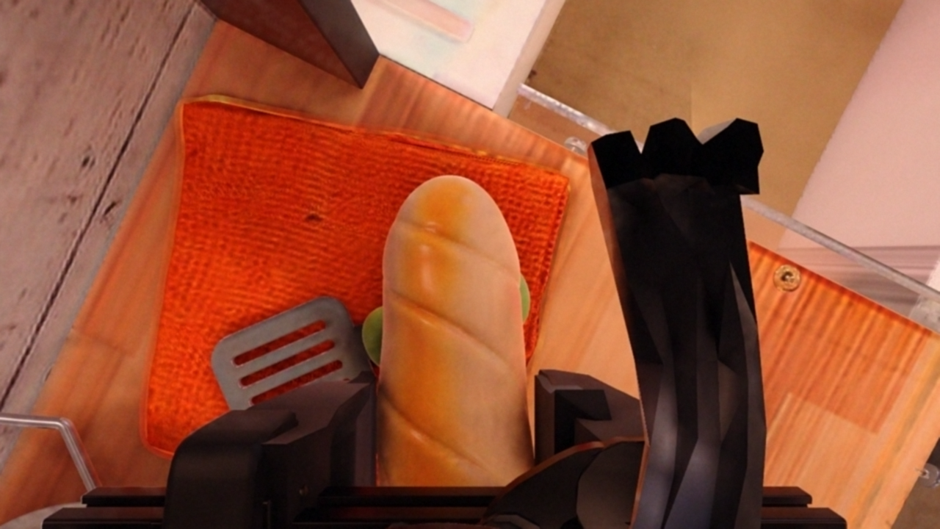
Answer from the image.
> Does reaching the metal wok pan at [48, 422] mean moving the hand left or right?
Left
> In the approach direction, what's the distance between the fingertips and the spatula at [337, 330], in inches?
Around 1.4 inches
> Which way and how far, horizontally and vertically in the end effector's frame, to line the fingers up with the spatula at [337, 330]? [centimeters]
3.4 centimeters left, 1.7 centimeters up
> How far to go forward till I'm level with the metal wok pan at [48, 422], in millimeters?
Around 15 millimeters
